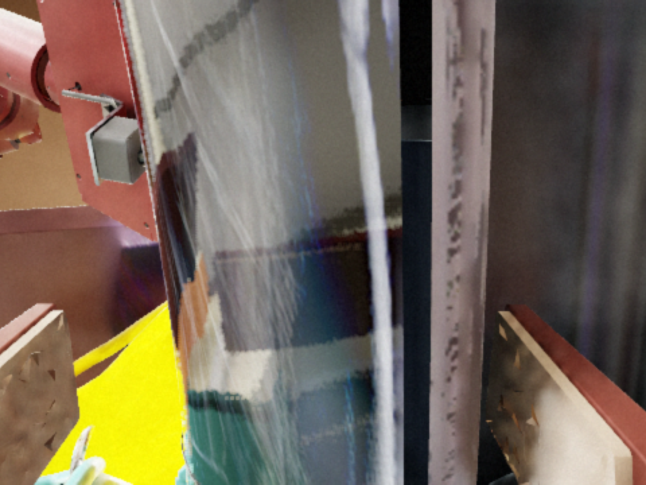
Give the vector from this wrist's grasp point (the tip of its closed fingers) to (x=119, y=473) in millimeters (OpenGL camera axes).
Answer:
(-299, -325, -698)

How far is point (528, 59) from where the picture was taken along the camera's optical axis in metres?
0.156

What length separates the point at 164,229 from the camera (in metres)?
0.097

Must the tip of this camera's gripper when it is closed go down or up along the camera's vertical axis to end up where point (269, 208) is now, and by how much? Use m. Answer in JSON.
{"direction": "up", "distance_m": 0.027}

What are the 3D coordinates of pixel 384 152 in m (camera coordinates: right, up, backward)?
(0.007, 0.010, -0.059)

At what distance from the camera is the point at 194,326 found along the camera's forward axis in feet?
0.313

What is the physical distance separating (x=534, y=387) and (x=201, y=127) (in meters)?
0.061

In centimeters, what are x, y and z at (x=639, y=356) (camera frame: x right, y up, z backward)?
(10.1, -3.6, -17.2)

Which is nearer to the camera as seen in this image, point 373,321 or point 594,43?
point 373,321

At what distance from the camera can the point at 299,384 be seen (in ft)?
0.254

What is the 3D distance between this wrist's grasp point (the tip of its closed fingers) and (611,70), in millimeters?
131

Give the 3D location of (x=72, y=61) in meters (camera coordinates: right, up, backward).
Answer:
(-0.130, 0.094, -0.274)

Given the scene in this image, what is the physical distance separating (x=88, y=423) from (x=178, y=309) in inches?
30.54

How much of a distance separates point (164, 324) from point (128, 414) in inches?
6.55

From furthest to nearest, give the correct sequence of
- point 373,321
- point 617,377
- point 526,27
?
point 617,377, point 526,27, point 373,321

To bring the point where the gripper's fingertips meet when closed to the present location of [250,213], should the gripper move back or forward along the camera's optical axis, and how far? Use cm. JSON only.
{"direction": "back", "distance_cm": 2.3}

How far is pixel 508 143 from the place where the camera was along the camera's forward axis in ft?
0.525

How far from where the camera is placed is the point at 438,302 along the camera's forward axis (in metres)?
0.063

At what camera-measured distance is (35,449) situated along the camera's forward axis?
0.083 meters

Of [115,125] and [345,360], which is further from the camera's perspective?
[115,125]

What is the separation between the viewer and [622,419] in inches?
2.46

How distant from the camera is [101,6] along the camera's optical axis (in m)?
0.241

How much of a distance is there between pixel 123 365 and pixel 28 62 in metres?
0.530

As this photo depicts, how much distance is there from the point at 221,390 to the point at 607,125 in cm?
13.7

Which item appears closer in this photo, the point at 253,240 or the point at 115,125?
the point at 253,240

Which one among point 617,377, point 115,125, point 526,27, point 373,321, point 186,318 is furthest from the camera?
point 115,125

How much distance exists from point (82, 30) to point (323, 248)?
0.806 ft
